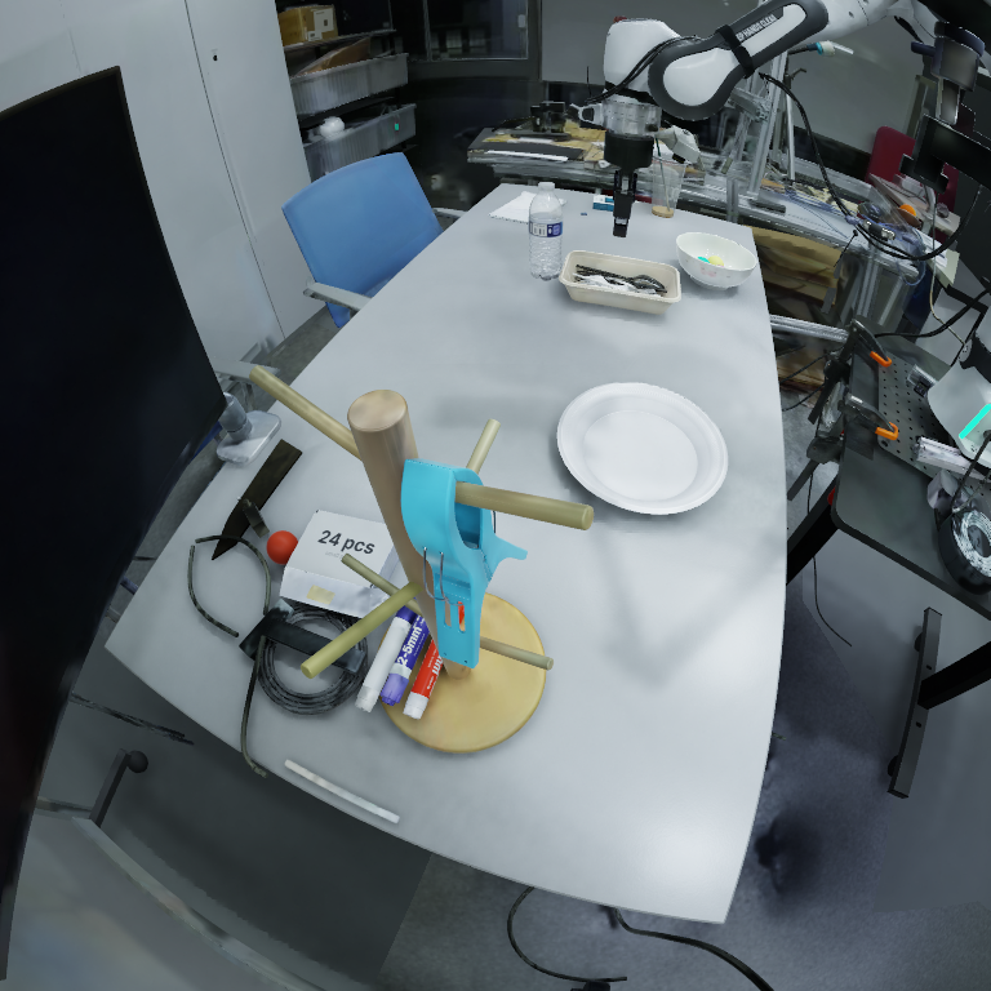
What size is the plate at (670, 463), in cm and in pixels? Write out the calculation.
True size ≈ 22.2 cm
Opposite edges: (560, 420), (725, 475)
Size in pixels = √((725 − 560)² + (475 − 420)²) = 174 px
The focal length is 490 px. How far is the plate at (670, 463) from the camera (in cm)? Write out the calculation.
Depth = focal length × true size ÷ size in pixels = 490 × 22.2 ÷ 174 = 62.5 cm
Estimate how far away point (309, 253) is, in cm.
105.1
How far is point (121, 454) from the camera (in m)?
0.327
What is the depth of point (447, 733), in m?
0.408
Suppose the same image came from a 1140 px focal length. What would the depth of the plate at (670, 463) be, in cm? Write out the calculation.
Depth = focal length × true size ÷ size in pixels = 1140 × 22.2 ÷ 174 = 145.4 cm
